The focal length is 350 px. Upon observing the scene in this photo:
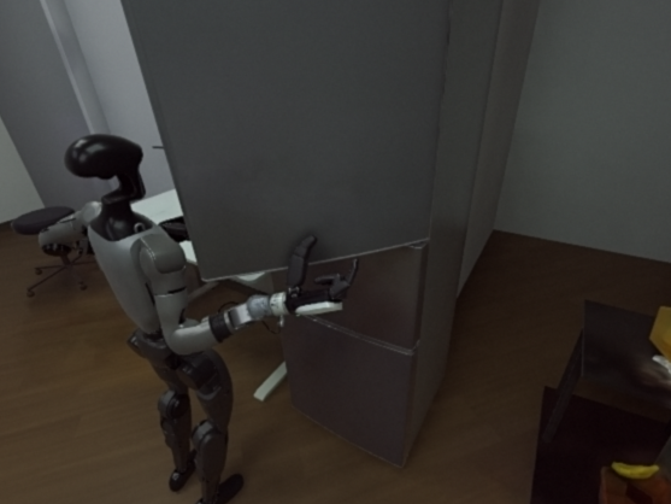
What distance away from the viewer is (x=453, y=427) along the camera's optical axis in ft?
5.014

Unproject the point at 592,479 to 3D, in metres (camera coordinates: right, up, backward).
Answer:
(0.951, -0.844, -1.269)

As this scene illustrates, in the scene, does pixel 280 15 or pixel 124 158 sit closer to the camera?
pixel 280 15

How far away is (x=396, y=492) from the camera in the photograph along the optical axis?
1.309m

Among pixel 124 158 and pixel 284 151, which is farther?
pixel 124 158

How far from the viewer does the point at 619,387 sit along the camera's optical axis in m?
1.013

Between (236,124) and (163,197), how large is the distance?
1.734 m

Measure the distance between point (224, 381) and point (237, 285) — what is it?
145.3 centimetres

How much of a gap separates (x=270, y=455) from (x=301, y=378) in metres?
0.362

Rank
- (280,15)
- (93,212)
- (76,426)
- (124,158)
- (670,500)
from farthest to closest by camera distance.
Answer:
(76,426) → (670,500) → (93,212) → (124,158) → (280,15)

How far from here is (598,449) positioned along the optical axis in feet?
4.476

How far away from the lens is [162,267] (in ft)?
2.413

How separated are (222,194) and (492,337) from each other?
1840 millimetres

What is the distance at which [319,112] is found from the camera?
0.655 metres

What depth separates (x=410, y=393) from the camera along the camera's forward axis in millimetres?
1147

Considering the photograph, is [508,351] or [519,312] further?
[519,312]

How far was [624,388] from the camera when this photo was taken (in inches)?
39.73

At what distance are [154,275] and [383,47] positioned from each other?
633 mm

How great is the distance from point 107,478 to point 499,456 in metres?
1.599

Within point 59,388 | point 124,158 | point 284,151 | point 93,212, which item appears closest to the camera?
point 284,151

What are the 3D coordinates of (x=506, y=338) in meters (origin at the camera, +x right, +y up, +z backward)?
(0.985, -0.498, -1.990)

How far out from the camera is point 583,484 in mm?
1256

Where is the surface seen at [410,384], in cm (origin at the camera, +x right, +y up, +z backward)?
(24.1, -42.8, -111.7)
